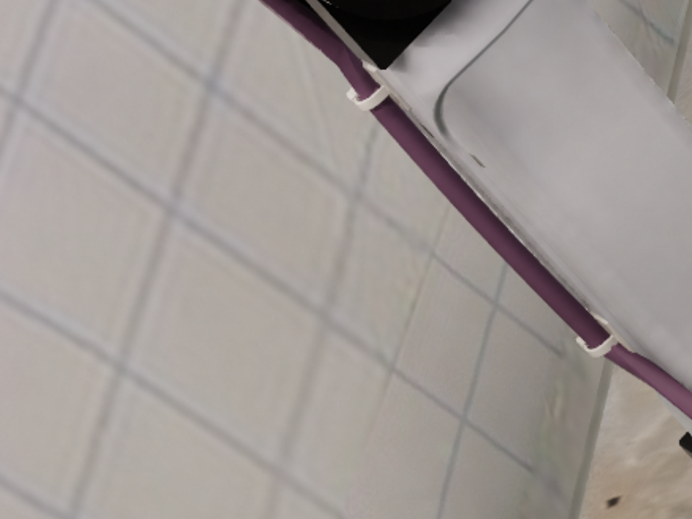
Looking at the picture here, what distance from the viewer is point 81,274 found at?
105.8cm

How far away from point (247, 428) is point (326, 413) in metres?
0.05

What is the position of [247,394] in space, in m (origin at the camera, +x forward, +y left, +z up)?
(1.099, 0.041, -0.056)

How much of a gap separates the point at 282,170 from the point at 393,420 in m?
0.12

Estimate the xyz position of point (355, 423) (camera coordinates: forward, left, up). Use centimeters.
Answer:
(113.6, -0.4, -7.0)

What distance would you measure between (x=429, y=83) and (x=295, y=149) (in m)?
0.47

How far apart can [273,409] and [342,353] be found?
5.1 centimetres

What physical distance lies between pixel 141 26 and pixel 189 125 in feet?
0.15

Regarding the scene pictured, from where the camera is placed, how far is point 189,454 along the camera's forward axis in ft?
3.51

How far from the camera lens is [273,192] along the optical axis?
3.743ft

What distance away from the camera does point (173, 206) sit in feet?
3.61

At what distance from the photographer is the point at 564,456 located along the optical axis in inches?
47.99

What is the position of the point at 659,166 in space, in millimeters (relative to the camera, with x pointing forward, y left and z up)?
(725, -86, 25)

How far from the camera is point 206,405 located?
1.08m

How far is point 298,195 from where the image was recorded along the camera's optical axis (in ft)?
3.77

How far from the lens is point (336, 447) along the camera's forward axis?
3.690 feet

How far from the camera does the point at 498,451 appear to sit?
1.19m
